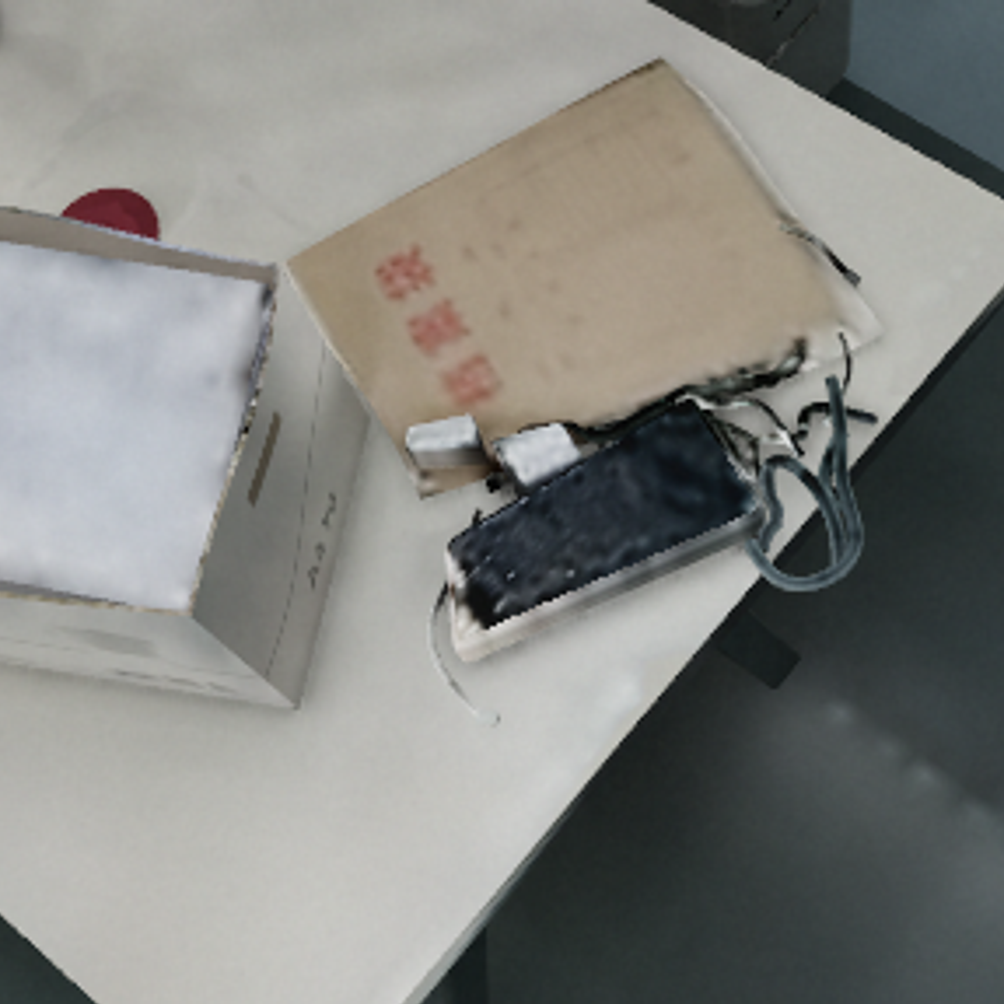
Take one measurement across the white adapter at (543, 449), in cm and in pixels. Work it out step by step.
Physical size ≈ 5.2 cm
Opposite edges: (503, 470), (569, 437)
Apparent size = √((569 - 503)² + (470 - 437)²) = 74 px
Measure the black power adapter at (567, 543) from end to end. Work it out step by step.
Physical size ≈ 22.1 cm
Opposite edges: (448, 603), (734, 460)
Apparent size = √((734 - 448)² + (603 - 460)²) = 320 px
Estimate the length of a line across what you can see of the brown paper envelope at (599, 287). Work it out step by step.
Physical size ≈ 35.0 cm
Opposite edges: (374, 410), (779, 189)
Apparent size = √((779 - 374)² + (410 - 189)²) = 461 px
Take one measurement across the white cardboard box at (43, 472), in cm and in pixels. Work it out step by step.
Physical size ≈ 30.8 cm
Opposite edges: (2, 660), (98, 227)
Apparent size = √((98 - 2)² + (660 - 227)²) = 444 px
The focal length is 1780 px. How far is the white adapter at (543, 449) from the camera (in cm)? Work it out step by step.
Depth = focal length · physical size / apparent size = 1780 · 5.2 / 74 = 125.1 cm
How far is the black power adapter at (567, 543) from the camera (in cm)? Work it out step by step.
Depth = focal length · physical size / apparent size = 1780 · 22.1 / 320 = 122.9 cm
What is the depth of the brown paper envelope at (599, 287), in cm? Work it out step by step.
Depth = focal length · physical size / apparent size = 1780 · 35.0 / 461 = 135.1 cm
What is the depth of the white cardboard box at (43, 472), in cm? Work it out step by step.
Depth = focal length · physical size / apparent size = 1780 · 30.8 / 444 = 123.5 cm
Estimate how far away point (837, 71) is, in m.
2.196
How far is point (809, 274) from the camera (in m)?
1.316
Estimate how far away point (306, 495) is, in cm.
119.8
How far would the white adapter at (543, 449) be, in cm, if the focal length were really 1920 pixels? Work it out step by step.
Depth = focal length · physical size / apparent size = 1920 · 5.2 / 74 = 134.9 cm
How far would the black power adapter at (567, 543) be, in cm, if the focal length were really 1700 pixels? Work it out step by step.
Depth = focal length · physical size / apparent size = 1700 · 22.1 / 320 = 117.4 cm
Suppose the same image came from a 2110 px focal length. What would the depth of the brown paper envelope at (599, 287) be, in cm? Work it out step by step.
Depth = focal length · physical size / apparent size = 2110 · 35.0 / 461 = 160.2 cm
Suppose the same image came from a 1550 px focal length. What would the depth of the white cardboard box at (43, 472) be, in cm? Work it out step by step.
Depth = focal length · physical size / apparent size = 1550 · 30.8 / 444 = 107.5 cm
